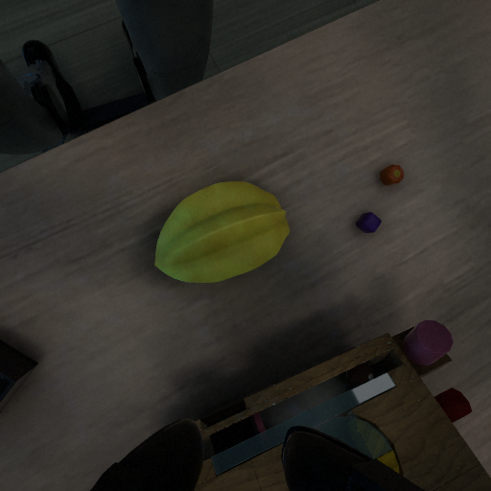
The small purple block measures 1.7 centimeters across.
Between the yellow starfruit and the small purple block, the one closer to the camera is the yellow starfruit.
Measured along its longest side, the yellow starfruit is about 9.1 centimeters.
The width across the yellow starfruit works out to 6.4 centimeters.
